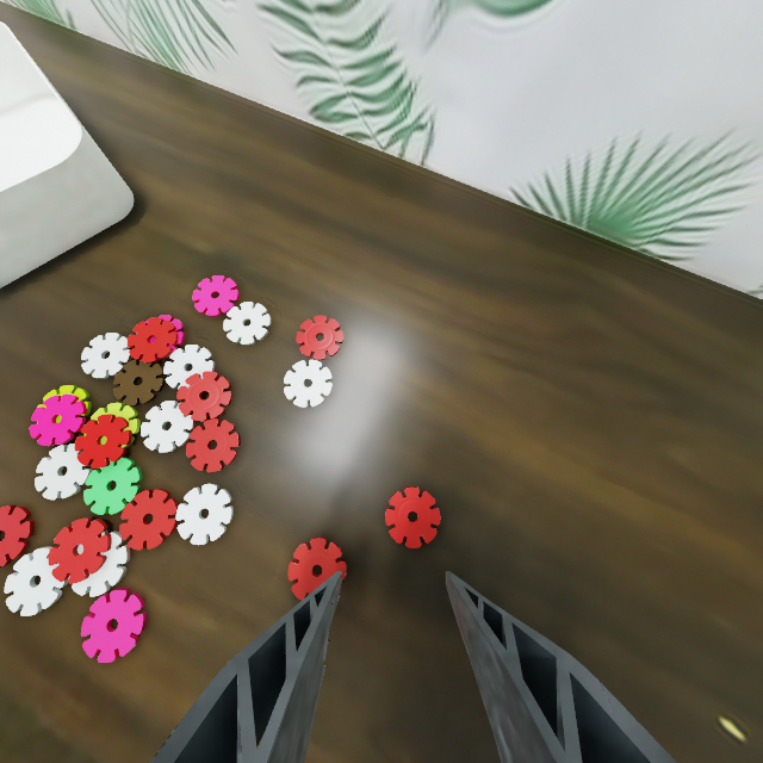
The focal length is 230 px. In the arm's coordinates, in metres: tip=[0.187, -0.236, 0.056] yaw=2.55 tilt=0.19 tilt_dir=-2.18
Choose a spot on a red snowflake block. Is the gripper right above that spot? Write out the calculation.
Red snowflake block: pixel (421, 507)
Going straight down, the gripper lands at: (388, 523)
Error right in the image ≈ 0.018 m
Error up in the image ≈ 0.009 m
Image right, in the arm's axes = (cos(yaw), sin(yaw)) = (cos(2.55), sin(2.55)) = (-0.830, 0.558)
Image up, in the arm's axes = (-sin(yaw), cos(yaw)) = (-0.558, -0.830)
Move = error right * image right + error up * image up = 0.018 * (-0.830, 0.558) + 0.009 * (-0.558, -0.830) = (-0.020, 0.003) m
Target = tip + move = (0.187, -0.236) + (-0.020, 0.003) = (0.167, -0.233) m
Distance to move = sqrt((-0.020)^2 + 0.003^2) = 0.02022 m
Lined up (within 0.02 m)? 0.02022 >= 0.02, so no
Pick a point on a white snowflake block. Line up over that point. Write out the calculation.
White snowflake block: pixel (198, 365)
Going straight down, the gripper lands at: (388, 523)
Error right in the image ≈ -0.127 m
Error up in the image ≈ 0.096 m
Image right, in the arm's axes = (cos(yaw), sin(yaw)) = (cos(2.55), sin(2.55)) = (-0.830, 0.558)
Image up, in the arm's axes = (-sin(yaw), cos(yaw)) = (-0.558, -0.830)
Move = error right * image right + error up * image up = -0.127 * (-0.830, 0.558) + 0.096 * (-0.558, -0.830) = (0.052, -0.151) m
Target = tip + move = (0.187, -0.236) + (0.052, -0.151) = (0.239, -0.387) m
Distance to move = sqrt(0.052^2 + (-0.151)^2) = 0.160 m
Already lined up (within 0.02 m)? 0.160 >= 0.02, so no
